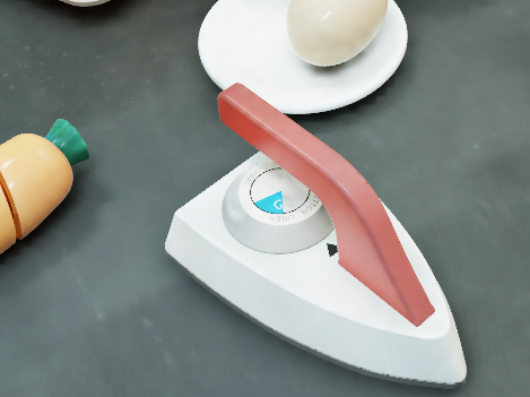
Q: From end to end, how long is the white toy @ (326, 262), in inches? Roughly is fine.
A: Probably 5 inches.
